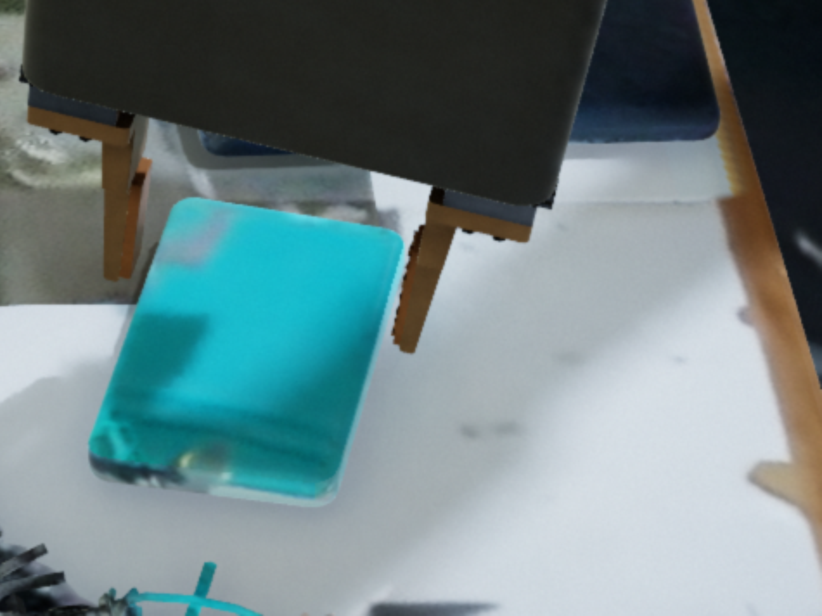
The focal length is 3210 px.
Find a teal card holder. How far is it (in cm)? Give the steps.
Pixel: (231, 417)
Opposite edges: (131, 321), (368, 390)
Size in the image = √((368 − 131)² + (390 − 321)²) = 247 px
True size ≈ 7.0 cm
Depth = focal length × true size ÷ size in the image = 3210 × 7.0 ÷ 247 = 91.0 cm
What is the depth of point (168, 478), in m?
0.85
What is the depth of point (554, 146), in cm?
79.4
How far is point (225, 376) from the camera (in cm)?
87.4
